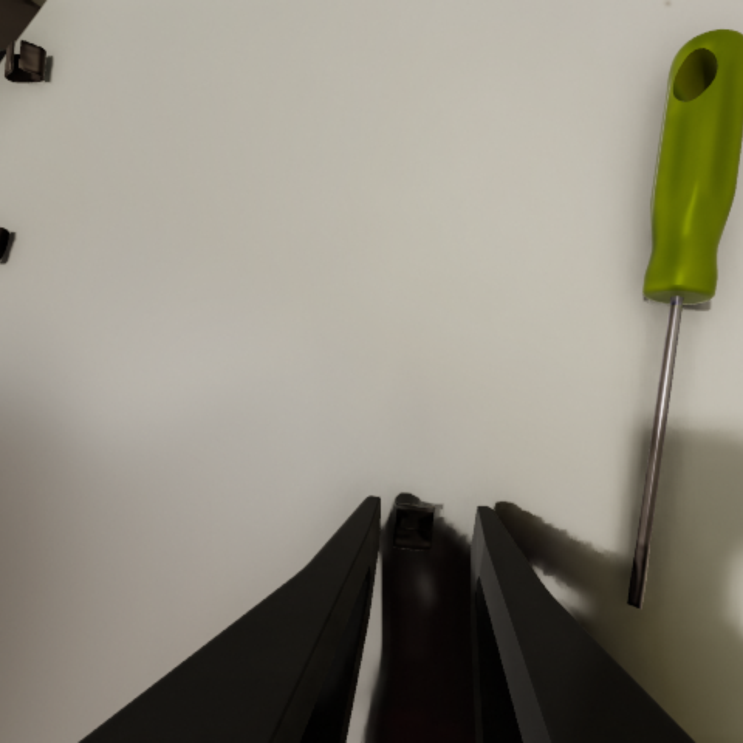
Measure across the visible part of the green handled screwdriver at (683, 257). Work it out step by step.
True size ≈ 14.2 cm
Edges: (634, 606), (716, 29)
Apparent size = √((716 − 634)² + (606 − 29)²) = 583 px
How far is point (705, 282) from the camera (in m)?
0.111
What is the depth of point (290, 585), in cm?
6.9
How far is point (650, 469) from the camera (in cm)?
11.5
